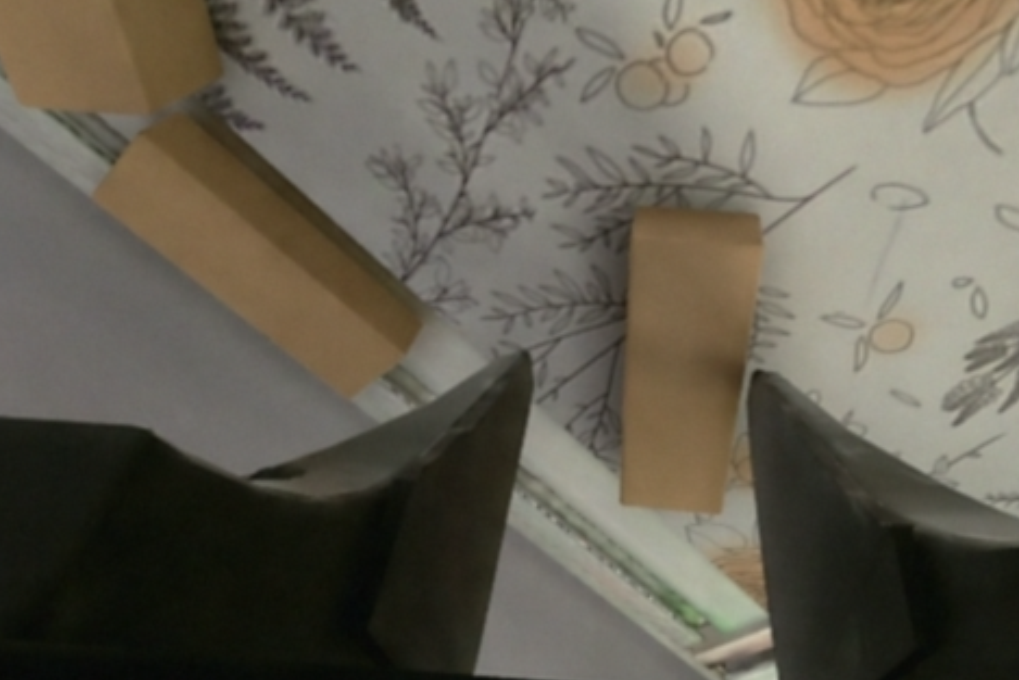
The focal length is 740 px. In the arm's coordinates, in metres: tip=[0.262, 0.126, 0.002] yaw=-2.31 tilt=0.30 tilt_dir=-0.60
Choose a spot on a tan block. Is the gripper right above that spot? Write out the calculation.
Tan block: pixel (678, 292)
Where the gripper would land: (645, 333)
Offset right in the image ≈ 0.006 m
Offset up in the image ≈ 0.011 m
Image right, in the arm's axes = (cos(yaw), sin(yaw)) = (cos(-2.31), sin(-2.31)) = (-0.674, -0.739)
Image up, in the arm's axes = (-sin(yaw), cos(yaw)) = (0.739, -0.674)
Move = offset right × image right + offset up × image up = 0.006 × (-0.674, -0.739) + 0.011 × (0.739, -0.674) = (0.004, -0.012) m
Goal = tip + move = (0.262, 0.126) + (0.004, -0.012) = (0.266, 0.114) m
Distance to move = √(0.004² + (-0.012)²) = 0.013 m
Lined up (within 0.02 m)? 0.013 < 0.02, so yes
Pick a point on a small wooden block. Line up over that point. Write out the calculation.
Small wooden block: pixel (155, 44)
Where the gripper would land: (645, 333)
Offset right in the image ≈ -0.085 m
Offset up in the image ≈ 0.055 m
Image right, in the arm's axes = (cos(yaw), sin(yaw)) = (cos(-2.31), sin(-2.31)) = (-0.674, -0.739)
Image up, in the arm's axes = (-sin(yaw), cos(yaw)) = (0.739, -0.674)
Move = offset right × image right + offset up × image up = -0.085 × (-0.674, -0.739) + 0.055 × (0.739, -0.674) = (0.098, 0.026) m
Goal = tip + move = (0.262, 0.126) + (0.098, 0.026) = (0.360, 0.152) m
Distance to move = √(0.098² + 0.026²) = 0.101 m
Lined up before moving (within 0.02 m)? 0.101 ≥ 0.02, so no
